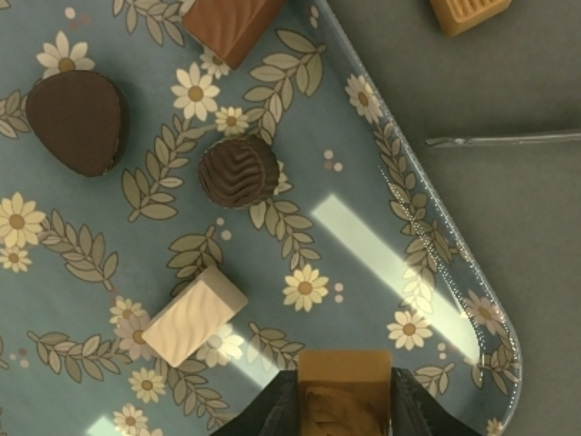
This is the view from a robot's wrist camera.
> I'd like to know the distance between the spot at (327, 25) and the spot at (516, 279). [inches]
4.7 inches
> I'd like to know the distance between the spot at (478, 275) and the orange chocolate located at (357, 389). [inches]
2.8 inches
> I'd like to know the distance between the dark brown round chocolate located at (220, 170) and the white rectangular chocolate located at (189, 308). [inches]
2.1 inches
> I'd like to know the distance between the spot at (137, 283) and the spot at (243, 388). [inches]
2.3 inches
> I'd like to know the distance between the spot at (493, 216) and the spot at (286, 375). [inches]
4.1 inches
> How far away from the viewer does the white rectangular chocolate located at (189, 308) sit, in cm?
18.8 centimeters
